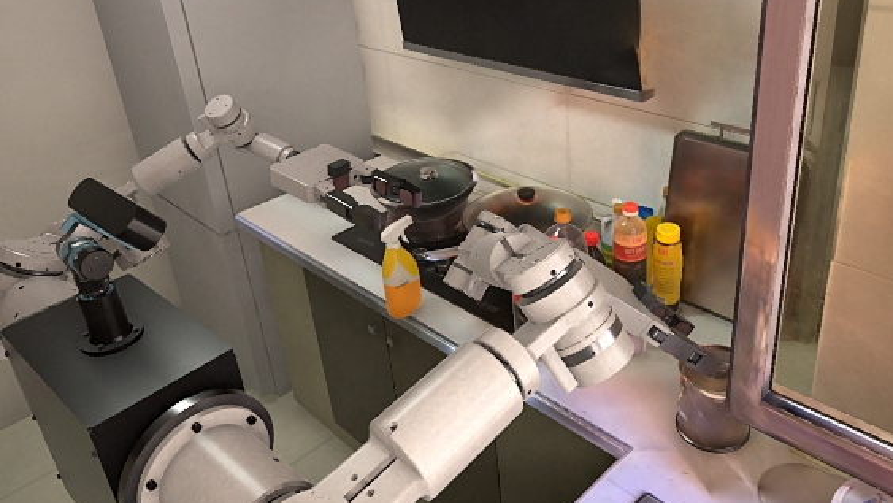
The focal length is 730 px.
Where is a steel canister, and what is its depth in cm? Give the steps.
Position in the image: (701, 416)
Edge pixels: (678, 398), (746, 442)
Size in pixels = √((746 − 678)² + (442 − 398)²) = 81 px
True size ≈ 14.5 cm
Distance = focal length × true size / size in pixels = 730 × 14.5 / 81 = 130.7 cm
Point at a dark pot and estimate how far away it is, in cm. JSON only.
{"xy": [422, 215], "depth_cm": 200.4}
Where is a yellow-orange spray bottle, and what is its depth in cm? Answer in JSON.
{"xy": [406, 292], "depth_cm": 172.9}
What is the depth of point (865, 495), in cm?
108.2
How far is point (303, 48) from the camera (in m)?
2.411
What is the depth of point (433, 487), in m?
0.676
